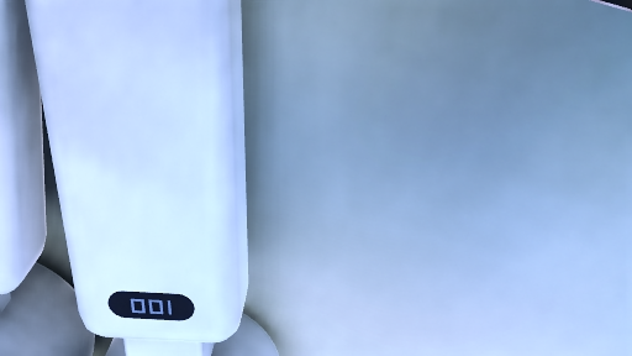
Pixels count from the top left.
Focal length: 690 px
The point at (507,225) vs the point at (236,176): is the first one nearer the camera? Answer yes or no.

No.

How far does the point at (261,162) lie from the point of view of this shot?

18.3 cm.

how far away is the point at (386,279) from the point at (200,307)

6.4 cm.

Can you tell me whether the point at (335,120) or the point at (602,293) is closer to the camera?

The point at (335,120).

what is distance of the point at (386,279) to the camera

20.6 cm.

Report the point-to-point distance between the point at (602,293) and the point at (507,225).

4.0 cm.

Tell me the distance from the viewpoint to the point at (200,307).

16.4 cm.

